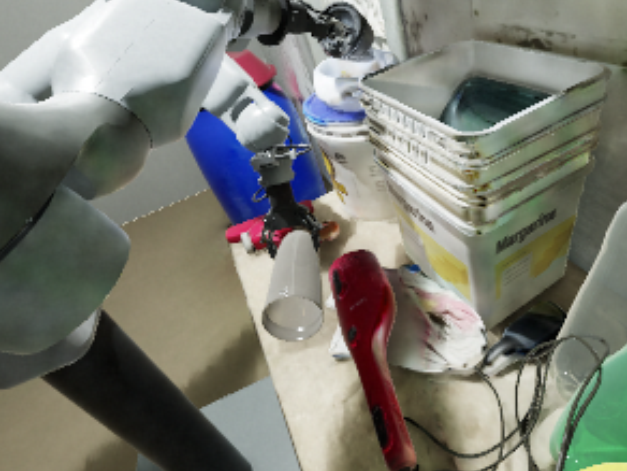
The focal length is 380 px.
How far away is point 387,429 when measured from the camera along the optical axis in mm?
480

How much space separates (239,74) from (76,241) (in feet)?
1.847

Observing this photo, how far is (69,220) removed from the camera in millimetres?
242

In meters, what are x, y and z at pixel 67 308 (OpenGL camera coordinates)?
(-0.129, -0.037, -0.244)

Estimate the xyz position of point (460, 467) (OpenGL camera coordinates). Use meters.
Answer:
(0.195, -0.294, -0.499)

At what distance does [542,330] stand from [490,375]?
0.103 m

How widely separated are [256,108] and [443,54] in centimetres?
35.1

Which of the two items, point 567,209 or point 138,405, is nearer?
point 567,209

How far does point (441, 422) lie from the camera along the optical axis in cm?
54.5

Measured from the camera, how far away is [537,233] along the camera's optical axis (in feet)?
1.688

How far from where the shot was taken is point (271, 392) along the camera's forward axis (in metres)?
1.418

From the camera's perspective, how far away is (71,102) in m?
0.281

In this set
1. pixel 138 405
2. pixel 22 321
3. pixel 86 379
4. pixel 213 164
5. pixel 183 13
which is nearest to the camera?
pixel 22 321

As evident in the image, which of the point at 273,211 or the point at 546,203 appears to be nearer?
the point at 546,203

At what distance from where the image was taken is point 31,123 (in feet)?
0.787

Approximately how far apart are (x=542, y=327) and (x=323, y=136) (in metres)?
0.535

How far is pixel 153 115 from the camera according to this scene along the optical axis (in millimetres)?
320

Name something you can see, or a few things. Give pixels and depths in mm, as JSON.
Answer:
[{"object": "rectangular tub", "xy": [432, 80], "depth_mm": 627}]
